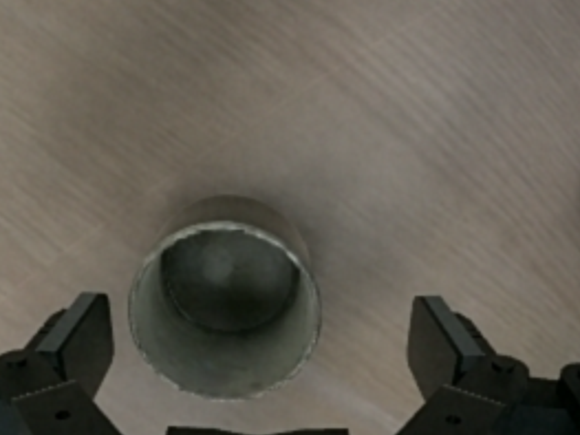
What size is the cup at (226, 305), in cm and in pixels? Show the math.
Real span ≈ 6.3 cm
Edge pixels: (184, 392), (275, 209)
Span in pixels = √((275 - 184)² + (392 - 209)²) = 204 px
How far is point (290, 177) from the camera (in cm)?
18.4
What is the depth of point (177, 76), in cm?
17.4
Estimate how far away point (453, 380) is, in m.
0.11
